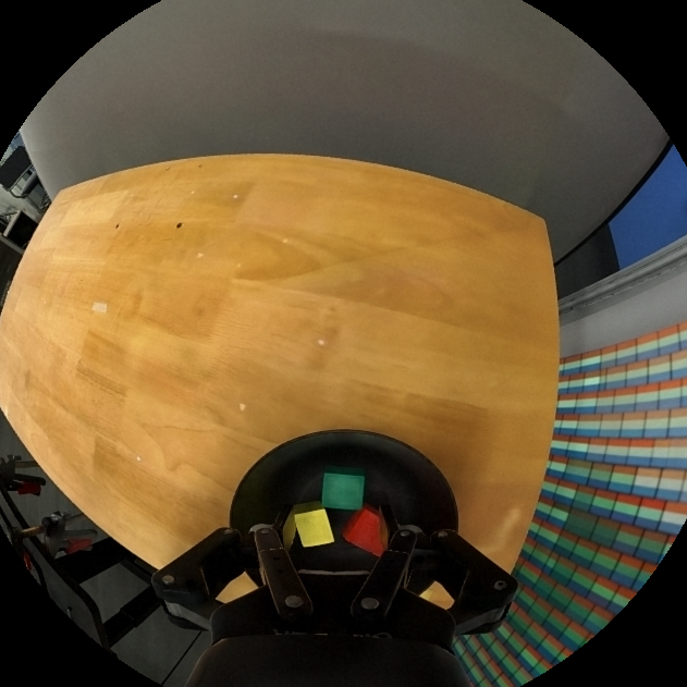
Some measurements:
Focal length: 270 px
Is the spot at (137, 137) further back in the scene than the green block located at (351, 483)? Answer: Yes.
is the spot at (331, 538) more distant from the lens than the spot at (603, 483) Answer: No.
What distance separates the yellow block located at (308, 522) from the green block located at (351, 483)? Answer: Approx. 5.0 cm.
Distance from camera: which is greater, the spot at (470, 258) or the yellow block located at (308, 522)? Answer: The spot at (470, 258).
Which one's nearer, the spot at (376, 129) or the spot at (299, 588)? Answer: The spot at (299, 588).
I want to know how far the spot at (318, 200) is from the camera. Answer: Approx. 30.0 cm.
